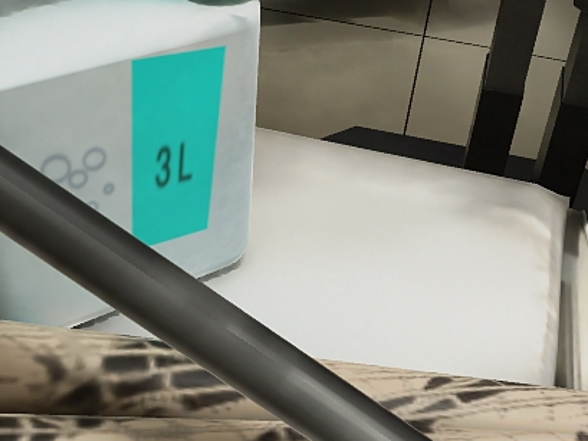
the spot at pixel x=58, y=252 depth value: 41 cm.
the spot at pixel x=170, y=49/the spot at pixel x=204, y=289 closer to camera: The spot at pixel x=204, y=289.
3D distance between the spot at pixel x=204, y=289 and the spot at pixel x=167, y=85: 13 cm.
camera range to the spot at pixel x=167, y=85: 51 cm.
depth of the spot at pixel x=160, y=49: 50 cm.
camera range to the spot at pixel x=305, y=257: 64 cm.
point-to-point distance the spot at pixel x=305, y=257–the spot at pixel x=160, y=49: 18 cm.
